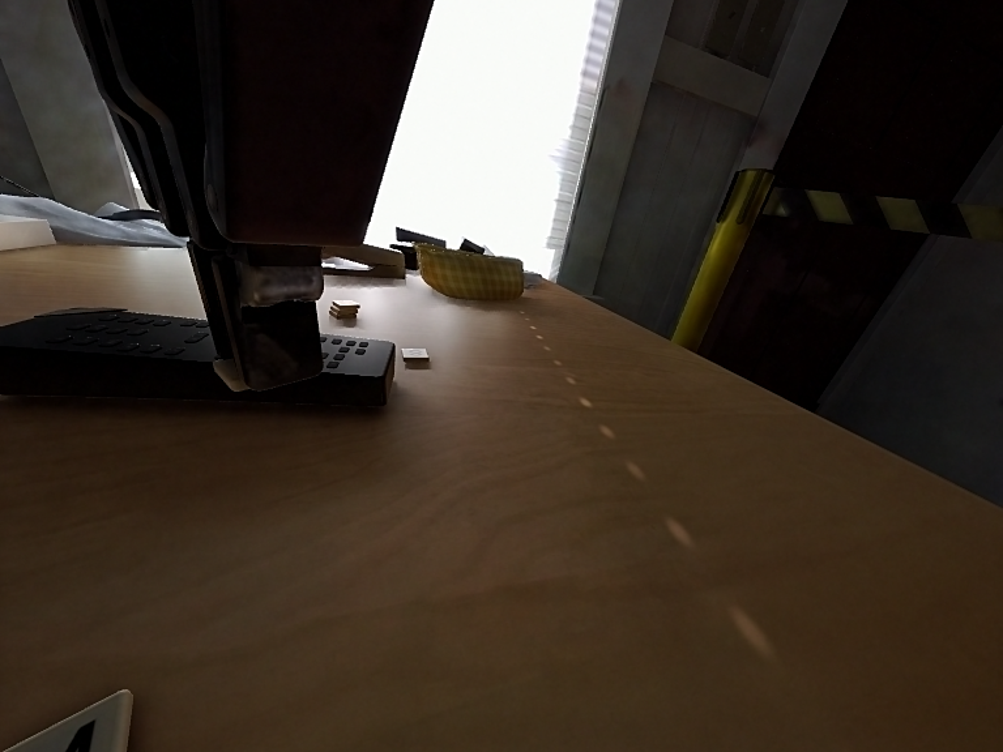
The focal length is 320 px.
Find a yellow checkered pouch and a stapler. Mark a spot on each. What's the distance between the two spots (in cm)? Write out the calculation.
Yellow checkered pouch: at (457, 282), depth: about 43.6 cm
Stapler: at (379, 265), depth: about 48.1 cm
Difference across the image: about 13.1 cm
Depth difference = 48.1 - 43.6 = 4.5 cm
Total distance = sqrt(difference across the image^2 + depth difference^2) = sqrt(13.1^2 + 4.5^2) = 13.9 cm
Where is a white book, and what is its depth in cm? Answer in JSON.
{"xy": [38, 234], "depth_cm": 36.0}
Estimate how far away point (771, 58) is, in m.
0.77
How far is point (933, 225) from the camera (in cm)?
54.7
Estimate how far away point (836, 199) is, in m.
0.59
